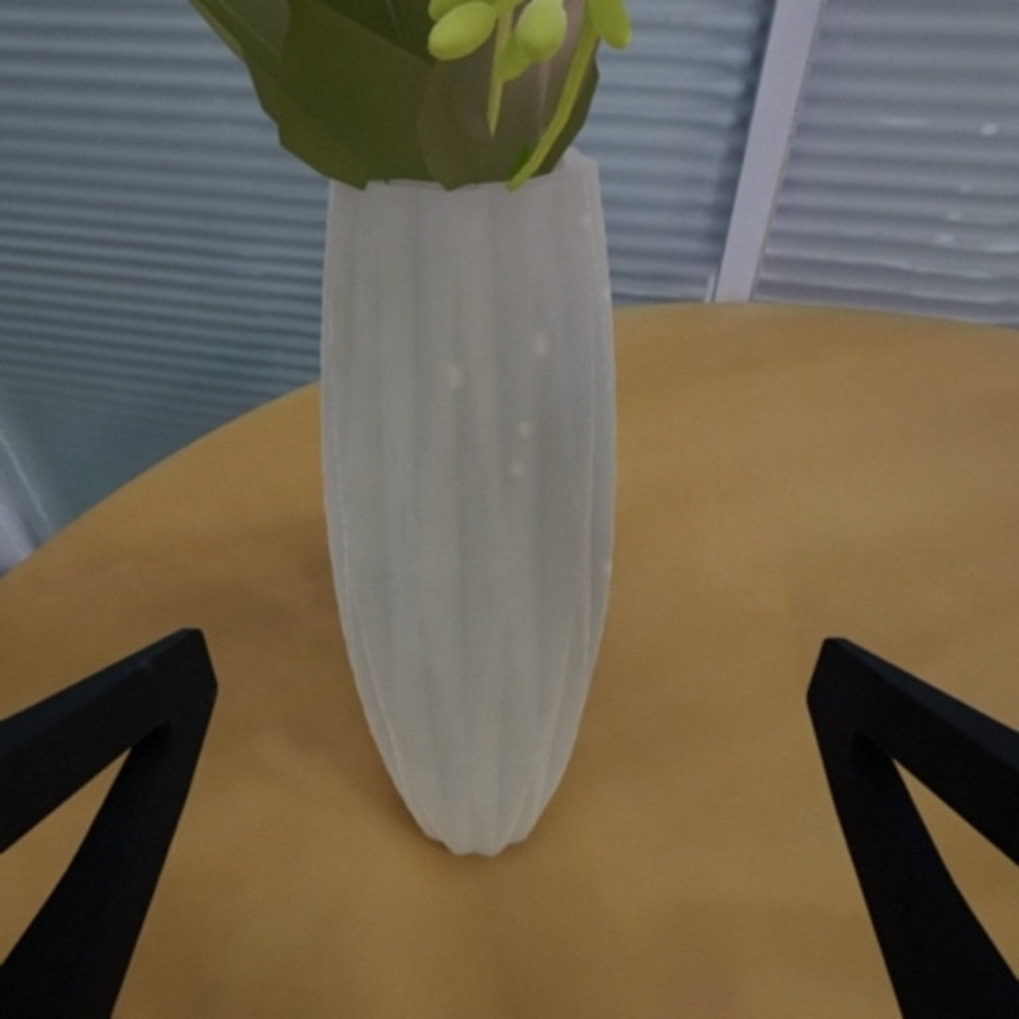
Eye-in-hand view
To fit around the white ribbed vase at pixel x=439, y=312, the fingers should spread 0.07m.
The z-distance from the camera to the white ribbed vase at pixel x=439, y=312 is 0.11m.
